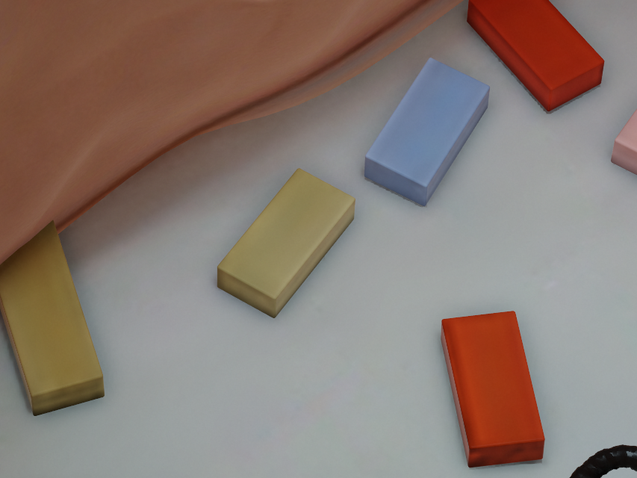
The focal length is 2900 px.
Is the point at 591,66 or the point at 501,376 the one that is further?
the point at 591,66

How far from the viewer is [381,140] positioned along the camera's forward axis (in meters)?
1.148

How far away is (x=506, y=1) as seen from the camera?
3.903 ft

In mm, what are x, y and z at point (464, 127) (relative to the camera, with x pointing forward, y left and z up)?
(1155, -58, 45)

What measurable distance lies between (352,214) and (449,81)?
0.073 meters

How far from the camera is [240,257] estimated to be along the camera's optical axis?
1.114 metres

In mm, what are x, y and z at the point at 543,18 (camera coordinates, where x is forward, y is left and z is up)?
(1186, -92, 90)

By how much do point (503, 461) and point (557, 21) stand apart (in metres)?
0.203

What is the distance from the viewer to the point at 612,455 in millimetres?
841

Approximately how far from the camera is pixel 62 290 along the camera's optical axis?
1.102 meters

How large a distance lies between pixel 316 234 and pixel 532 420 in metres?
0.116

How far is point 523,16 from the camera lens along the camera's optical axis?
118.5cm

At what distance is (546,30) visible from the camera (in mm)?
1182

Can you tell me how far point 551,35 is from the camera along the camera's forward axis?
3.873 feet

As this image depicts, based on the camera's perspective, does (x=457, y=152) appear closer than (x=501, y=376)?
No

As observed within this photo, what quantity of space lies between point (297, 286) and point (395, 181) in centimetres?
6.1

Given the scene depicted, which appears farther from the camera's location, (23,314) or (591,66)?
(591,66)
